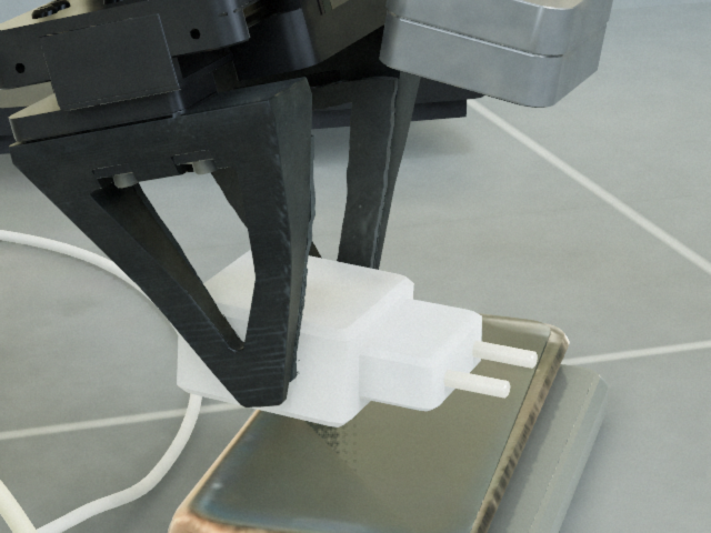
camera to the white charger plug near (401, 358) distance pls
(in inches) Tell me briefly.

Looks like 22.6 inches.

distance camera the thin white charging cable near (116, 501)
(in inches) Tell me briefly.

Roughly 24.9 inches from the viewpoint.

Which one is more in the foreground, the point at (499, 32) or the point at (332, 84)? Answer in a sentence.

The point at (499, 32) is closer to the camera.

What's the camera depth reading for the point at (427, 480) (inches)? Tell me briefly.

24.1 inches, roughly.

